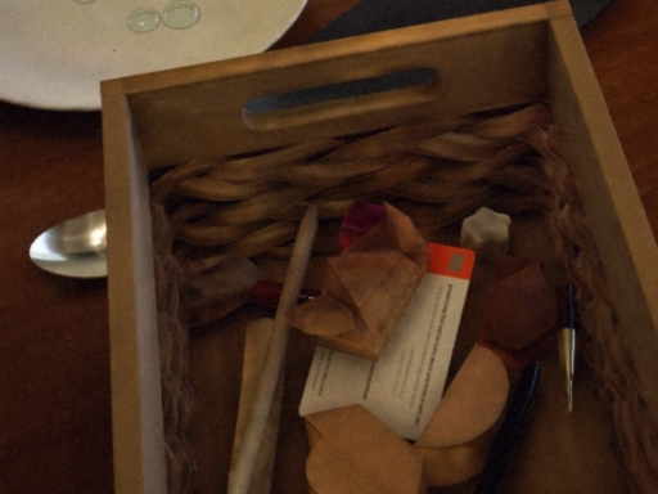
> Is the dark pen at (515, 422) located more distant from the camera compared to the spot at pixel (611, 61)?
no
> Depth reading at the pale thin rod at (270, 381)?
approx. 0.645 metres
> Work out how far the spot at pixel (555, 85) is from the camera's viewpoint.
approx. 0.653 metres
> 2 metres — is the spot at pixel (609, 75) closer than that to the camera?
yes
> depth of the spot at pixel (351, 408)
approx. 0.638 metres
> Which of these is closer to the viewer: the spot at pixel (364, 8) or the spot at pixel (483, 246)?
the spot at pixel (483, 246)
